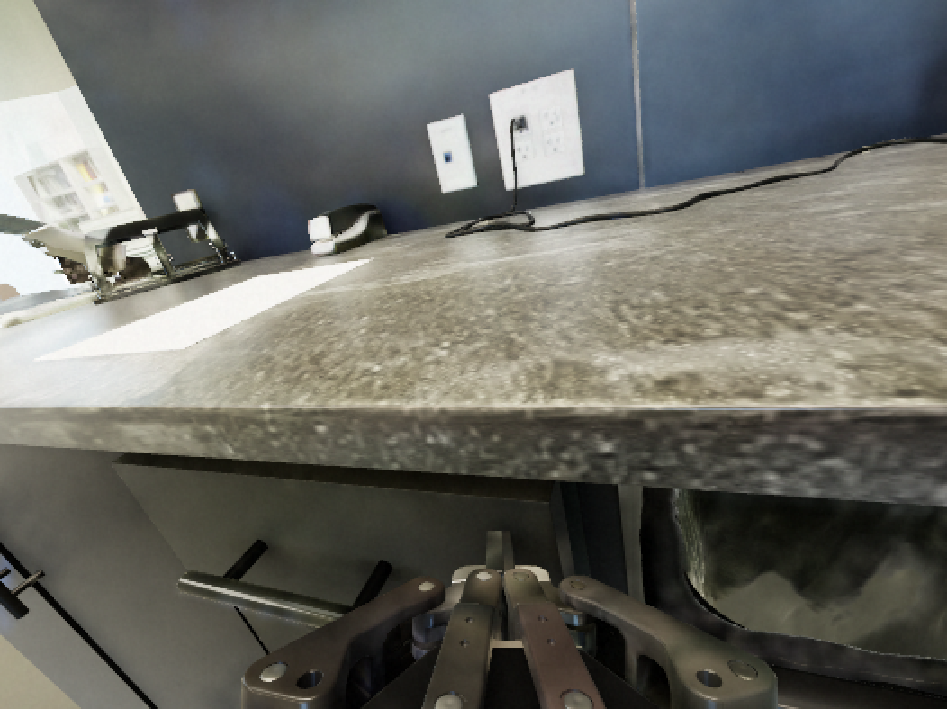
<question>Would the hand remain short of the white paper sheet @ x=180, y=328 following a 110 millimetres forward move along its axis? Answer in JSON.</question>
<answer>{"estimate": true}</answer>
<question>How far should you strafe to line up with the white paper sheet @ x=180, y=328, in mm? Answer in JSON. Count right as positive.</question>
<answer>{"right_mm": -300}</answer>
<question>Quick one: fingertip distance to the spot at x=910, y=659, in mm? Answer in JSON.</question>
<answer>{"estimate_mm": 237}</answer>
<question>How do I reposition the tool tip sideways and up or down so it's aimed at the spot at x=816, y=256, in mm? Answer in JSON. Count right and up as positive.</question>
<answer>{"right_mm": 175, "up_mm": 144}</answer>
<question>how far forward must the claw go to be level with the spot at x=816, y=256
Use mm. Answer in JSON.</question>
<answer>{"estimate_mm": 35}</answer>
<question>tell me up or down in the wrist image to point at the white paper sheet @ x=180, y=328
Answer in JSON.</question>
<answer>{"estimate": "up"}</answer>
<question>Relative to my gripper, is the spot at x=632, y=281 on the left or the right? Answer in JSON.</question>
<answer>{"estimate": "right"}</answer>
